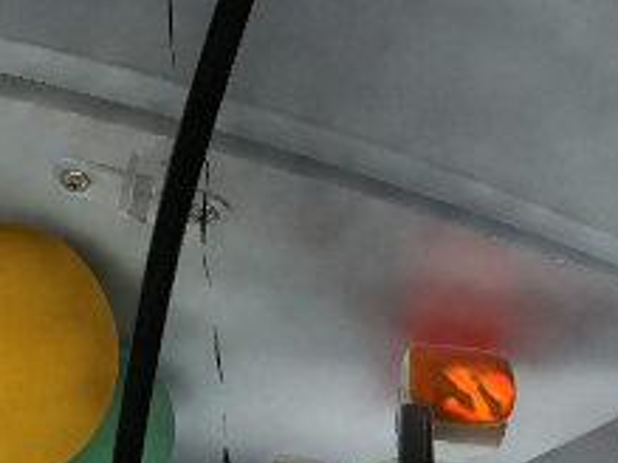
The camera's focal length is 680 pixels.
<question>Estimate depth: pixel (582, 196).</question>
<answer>Roughly 154 mm.</answer>
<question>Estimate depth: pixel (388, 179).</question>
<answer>Roughly 148 mm.</answer>
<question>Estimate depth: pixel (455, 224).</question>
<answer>Roughly 149 mm.</answer>
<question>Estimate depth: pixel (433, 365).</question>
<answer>Roughly 172 mm.</answer>
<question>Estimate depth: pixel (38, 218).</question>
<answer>Roughly 166 mm.</answer>
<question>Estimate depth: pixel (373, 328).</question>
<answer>Roughly 191 mm.</answer>
